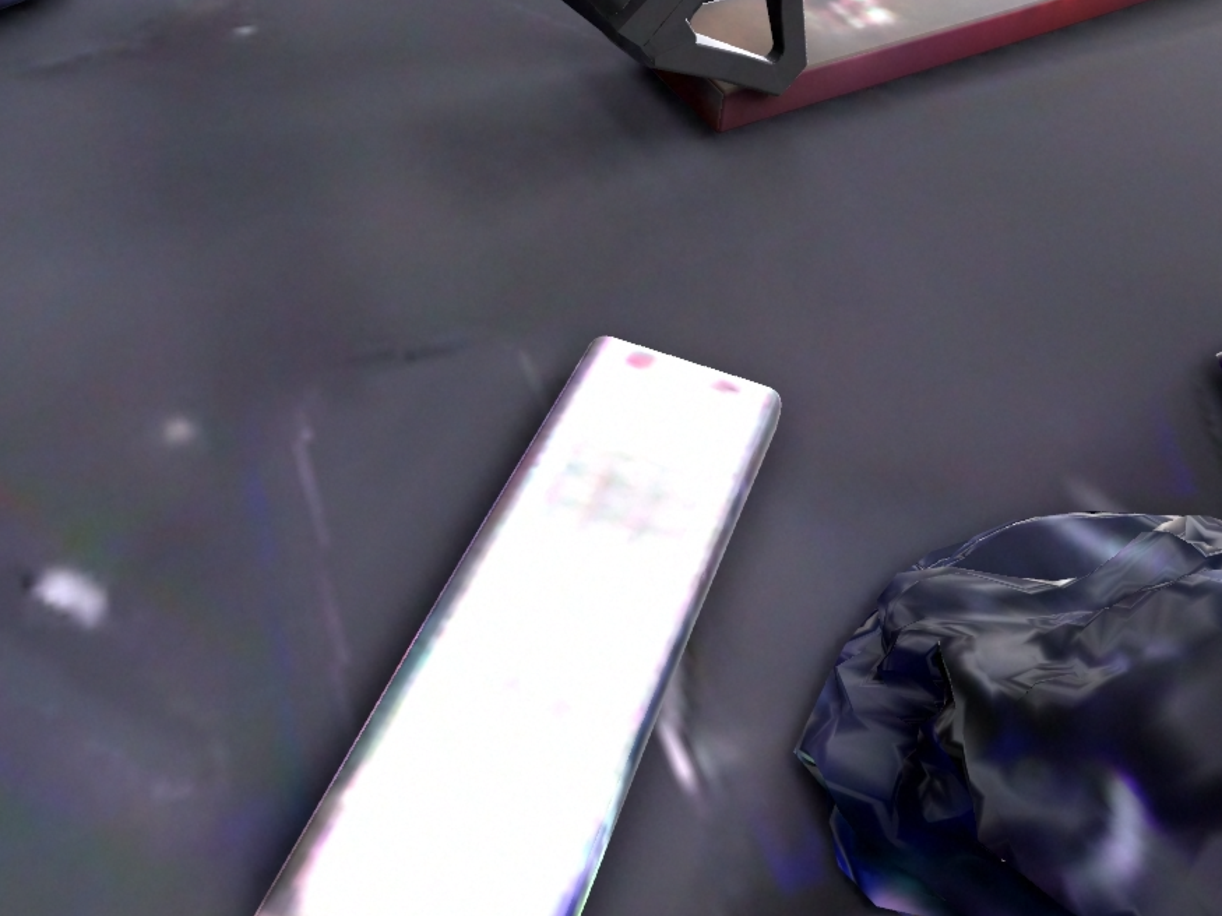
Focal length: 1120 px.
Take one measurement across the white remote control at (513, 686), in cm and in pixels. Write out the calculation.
Real span ≈ 5.3 cm
Edges: (410, 645), (648, 740)
Span in the image = √((648 − 410)² + (740 − 645)²) = 256 px
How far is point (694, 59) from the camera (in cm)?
33.0
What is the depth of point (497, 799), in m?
0.215
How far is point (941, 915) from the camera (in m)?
0.221
